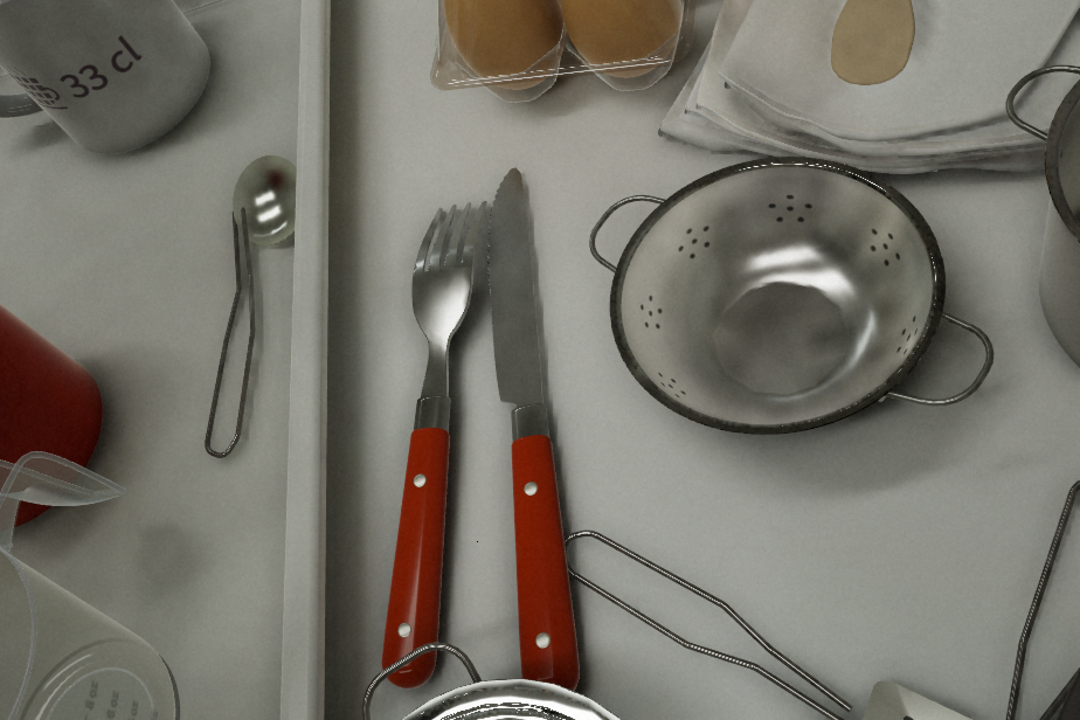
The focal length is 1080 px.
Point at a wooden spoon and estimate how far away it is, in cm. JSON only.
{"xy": [869, 11], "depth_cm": 38.5}
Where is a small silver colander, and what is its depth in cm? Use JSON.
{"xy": [776, 310], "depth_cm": 36.2}
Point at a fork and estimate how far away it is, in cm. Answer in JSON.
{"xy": [416, 531], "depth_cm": 35.9}
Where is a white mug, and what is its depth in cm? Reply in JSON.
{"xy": [106, 69], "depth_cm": 47.9}
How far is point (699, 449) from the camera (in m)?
0.354
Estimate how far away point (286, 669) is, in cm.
32.9
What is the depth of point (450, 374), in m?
0.401
